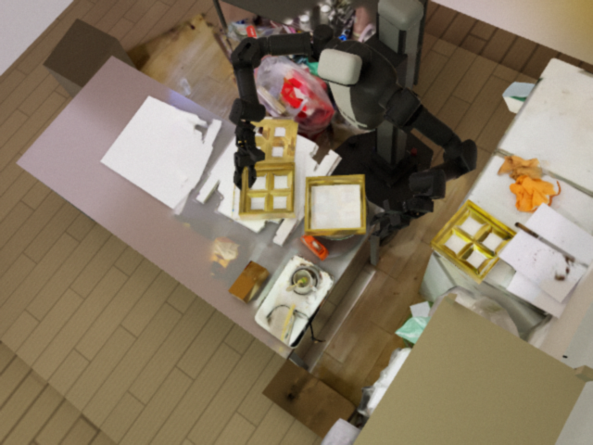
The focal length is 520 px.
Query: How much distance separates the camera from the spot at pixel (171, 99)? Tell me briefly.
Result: Somewhere near 2.80 m.
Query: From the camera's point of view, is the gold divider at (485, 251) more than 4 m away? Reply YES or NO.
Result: NO
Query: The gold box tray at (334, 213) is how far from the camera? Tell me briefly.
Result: Maybe 2.30 m.
